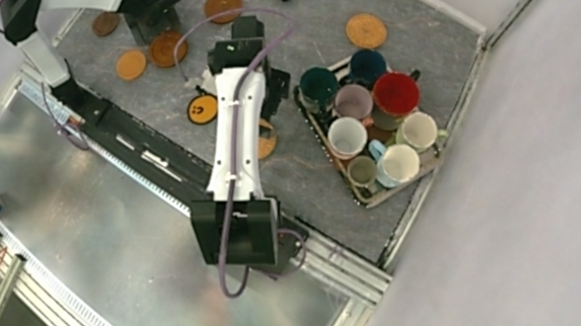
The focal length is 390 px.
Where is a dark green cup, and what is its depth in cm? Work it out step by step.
Location: (315, 89)
Opposite edges: (310, 111), (324, 67)
Size in the image = sqrt((324 - 310)**2 + (111 - 67)**2) = 46 px
Physical size ~ 10.8 cm
Depth = focal length * physical size / size in the image = 390 * 10.8 / 46 = 91.6 cm
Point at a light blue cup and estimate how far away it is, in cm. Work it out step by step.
Location: (395, 167)
Opposite edges: (377, 165), (416, 154)
Size in the image = sqrt((416 - 377)**2 + (165 - 154)**2) = 41 px
Physical size ~ 8.8 cm
Depth = focal length * physical size / size in the image = 390 * 8.8 / 41 = 83.7 cm
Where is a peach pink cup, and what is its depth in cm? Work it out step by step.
Location: (342, 140)
Opposite edges: (350, 117), (350, 157)
Size in the image = 157 - 117 = 40 px
Physical size ~ 8.8 cm
Depth = focal length * physical size / size in the image = 390 * 8.8 / 40 = 85.8 cm
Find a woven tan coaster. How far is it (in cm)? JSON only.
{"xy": [367, 24], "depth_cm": 98.4}
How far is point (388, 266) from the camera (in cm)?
90.0
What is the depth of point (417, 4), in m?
1.00
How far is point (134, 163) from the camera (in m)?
0.93
